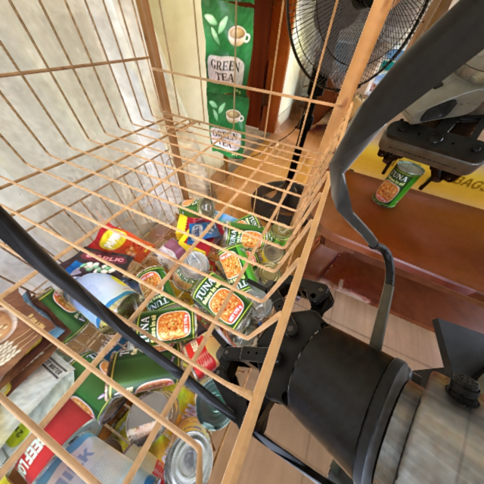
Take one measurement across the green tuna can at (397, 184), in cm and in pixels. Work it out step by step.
Actual size ≈ 5.3 cm
Endpoints: (387, 175), (406, 192)
Size in pixels = √((406 - 387)² + (192 - 175)²) = 25 px
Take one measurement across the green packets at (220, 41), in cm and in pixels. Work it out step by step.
Actual size ≈ 4.6 cm
Endpoints: (205, 41), (234, 41)
Size in pixels = 234 - 205 = 29 px
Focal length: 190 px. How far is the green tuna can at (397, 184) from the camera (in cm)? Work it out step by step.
Depth = focal length × actual size / size in pixels = 190 × 5.3 / 25 = 40.3 cm
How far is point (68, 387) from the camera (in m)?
0.244
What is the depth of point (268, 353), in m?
0.066
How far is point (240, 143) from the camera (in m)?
0.380
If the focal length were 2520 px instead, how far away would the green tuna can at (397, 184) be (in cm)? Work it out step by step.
Depth = focal length × actual size / size in pixels = 2520 × 5.3 / 25 = 534.2 cm
